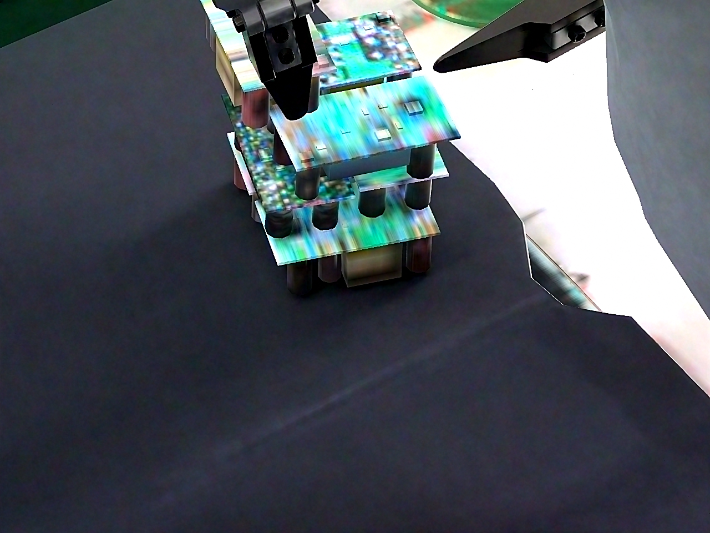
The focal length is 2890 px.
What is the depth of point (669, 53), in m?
0.48
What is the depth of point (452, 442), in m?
1.01
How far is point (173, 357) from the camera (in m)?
1.03
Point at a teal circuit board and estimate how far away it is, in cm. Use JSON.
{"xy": [339, 123], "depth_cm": 101.5}
